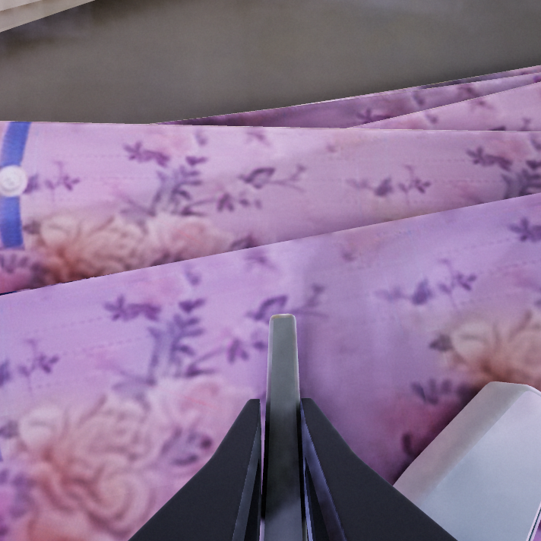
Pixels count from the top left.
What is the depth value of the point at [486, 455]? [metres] Looks like 0.103 metres.
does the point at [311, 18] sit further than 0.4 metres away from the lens no
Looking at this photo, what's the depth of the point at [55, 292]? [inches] Roughly 5.6 inches from the viewpoint.
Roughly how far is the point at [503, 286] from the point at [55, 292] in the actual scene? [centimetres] ~15.4 centimetres
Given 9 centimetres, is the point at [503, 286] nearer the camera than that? no
